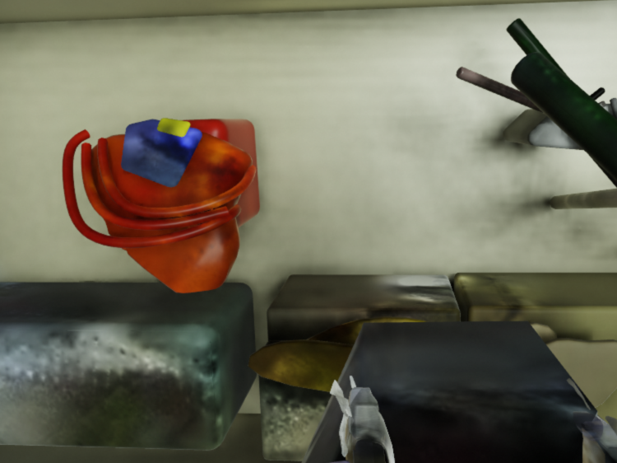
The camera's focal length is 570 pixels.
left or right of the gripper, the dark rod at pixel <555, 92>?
right
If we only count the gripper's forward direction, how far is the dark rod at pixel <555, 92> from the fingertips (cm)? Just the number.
7.0
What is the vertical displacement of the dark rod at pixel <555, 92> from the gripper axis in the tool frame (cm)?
up by 10.5
